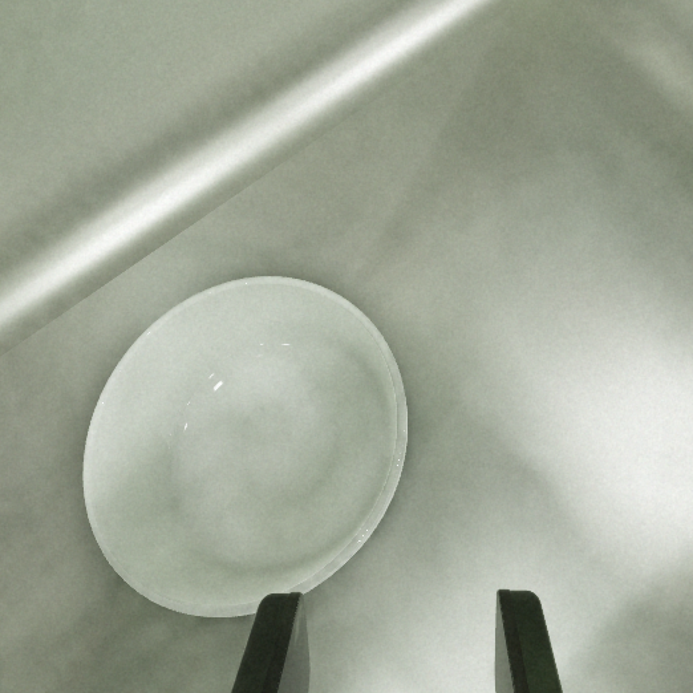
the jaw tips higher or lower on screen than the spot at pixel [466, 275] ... lower
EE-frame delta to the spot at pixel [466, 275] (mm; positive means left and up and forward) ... (-24, 13, 165)
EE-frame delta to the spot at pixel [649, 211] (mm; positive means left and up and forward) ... (-107, 38, 182)
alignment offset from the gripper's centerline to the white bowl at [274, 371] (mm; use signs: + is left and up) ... (61, -26)
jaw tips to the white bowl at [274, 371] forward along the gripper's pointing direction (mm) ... 150
